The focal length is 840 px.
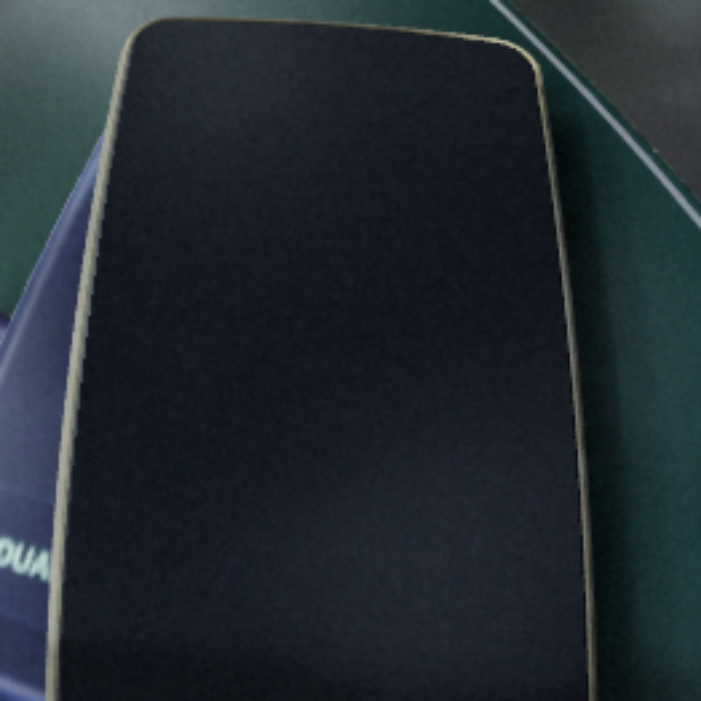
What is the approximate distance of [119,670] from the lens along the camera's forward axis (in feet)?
0.299

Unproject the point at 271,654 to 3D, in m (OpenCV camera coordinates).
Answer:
(-0.009, 0.036, 0.094)

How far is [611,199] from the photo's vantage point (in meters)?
0.136

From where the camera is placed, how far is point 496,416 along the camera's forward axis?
4.30 inches

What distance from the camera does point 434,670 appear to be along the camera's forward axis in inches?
3.74

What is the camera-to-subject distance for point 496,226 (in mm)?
121

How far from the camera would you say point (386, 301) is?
114mm

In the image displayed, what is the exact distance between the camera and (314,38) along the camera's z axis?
0.132 m

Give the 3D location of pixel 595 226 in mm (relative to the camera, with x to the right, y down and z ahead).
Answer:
(41, -22, 136)

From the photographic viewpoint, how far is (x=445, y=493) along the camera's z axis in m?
0.104

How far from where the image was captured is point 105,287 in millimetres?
111
